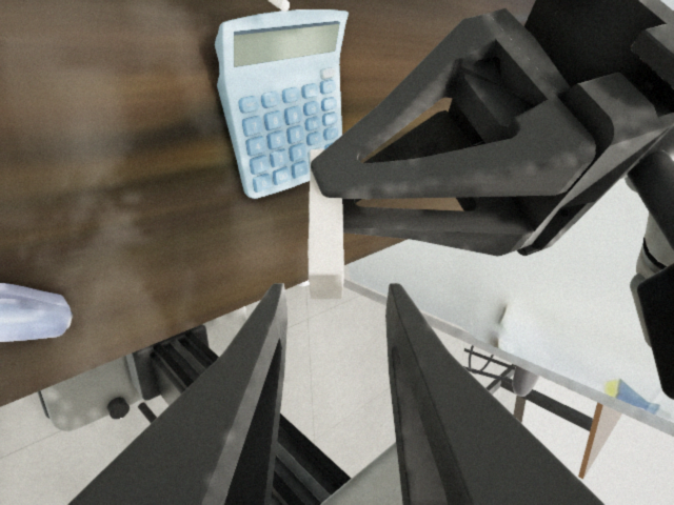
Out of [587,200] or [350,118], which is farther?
[350,118]

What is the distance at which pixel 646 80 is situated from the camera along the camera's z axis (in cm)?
11.7

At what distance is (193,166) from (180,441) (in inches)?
12.40

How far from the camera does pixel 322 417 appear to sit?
1.745m

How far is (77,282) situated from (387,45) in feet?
1.279

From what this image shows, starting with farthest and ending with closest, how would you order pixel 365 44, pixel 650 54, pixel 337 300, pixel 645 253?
pixel 337 300
pixel 365 44
pixel 645 253
pixel 650 54

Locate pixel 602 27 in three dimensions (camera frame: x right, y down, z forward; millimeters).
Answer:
(82, -69, 125)

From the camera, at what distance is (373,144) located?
136mm

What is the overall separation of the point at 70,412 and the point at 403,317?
1.000 metres

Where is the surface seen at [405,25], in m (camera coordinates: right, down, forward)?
(0.080, -0.263, 0.468)

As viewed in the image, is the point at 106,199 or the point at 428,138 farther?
the point at 106,199

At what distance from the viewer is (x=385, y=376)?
200.2 centimetres

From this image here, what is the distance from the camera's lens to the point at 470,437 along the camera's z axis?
6.1 cm

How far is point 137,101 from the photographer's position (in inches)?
11.87

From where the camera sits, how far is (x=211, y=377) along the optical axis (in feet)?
0.243

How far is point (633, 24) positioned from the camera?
4.56 inches

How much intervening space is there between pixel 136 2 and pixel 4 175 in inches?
5.83
